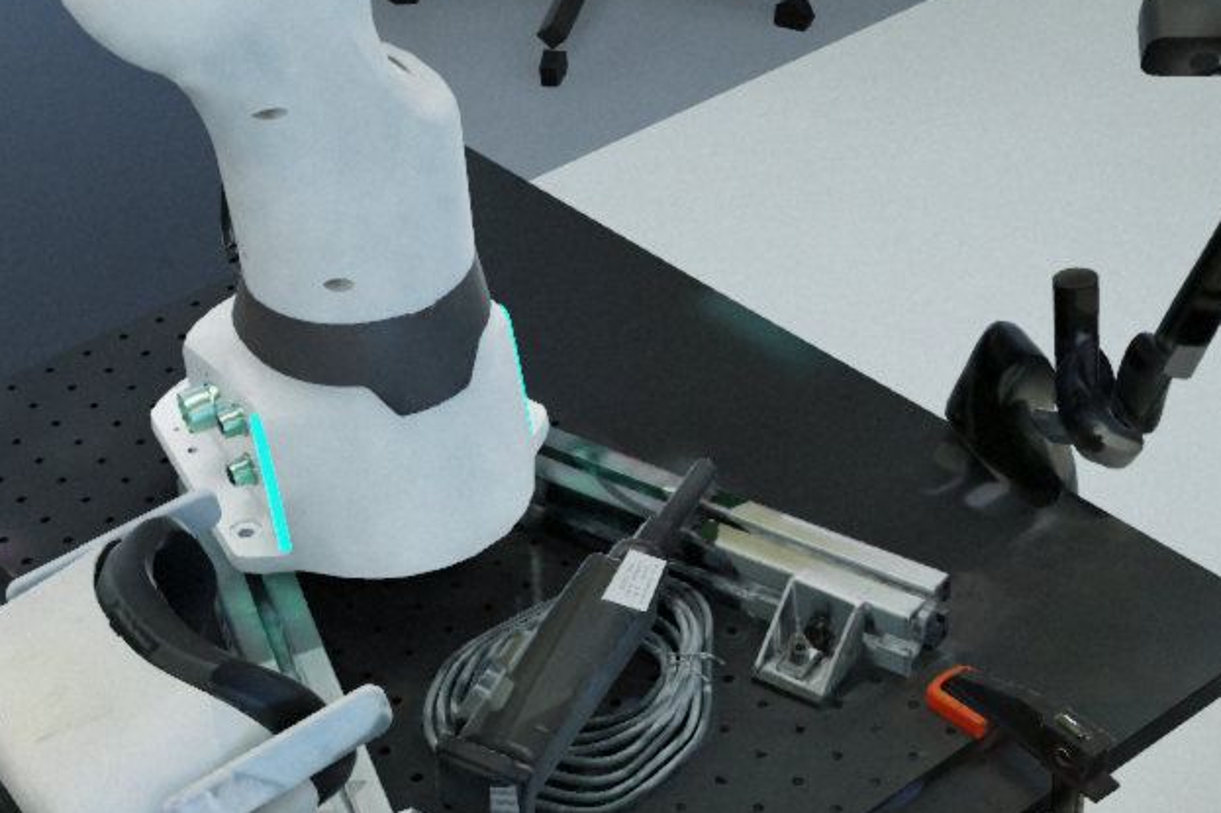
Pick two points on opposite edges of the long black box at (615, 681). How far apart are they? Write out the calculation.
Actual size ≈ 9.8 cm
Edges: (551, 599), (680, 763)
Apparent size = sqrt((680 - 551)^2 + (763 - 599)^2) = 209 px
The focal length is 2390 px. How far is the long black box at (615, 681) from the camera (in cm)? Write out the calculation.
Depth = focal length * actual size / apparent size = 2390 * 9.8 / 209 = 112.1 cm
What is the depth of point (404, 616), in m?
1.213
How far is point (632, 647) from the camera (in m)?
1.135
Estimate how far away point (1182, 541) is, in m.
2.458
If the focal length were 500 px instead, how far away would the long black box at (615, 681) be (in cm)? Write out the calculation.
Depth = focal length * actual size / apparent size = 500 * 9.8 / 209 = 23.4 cm
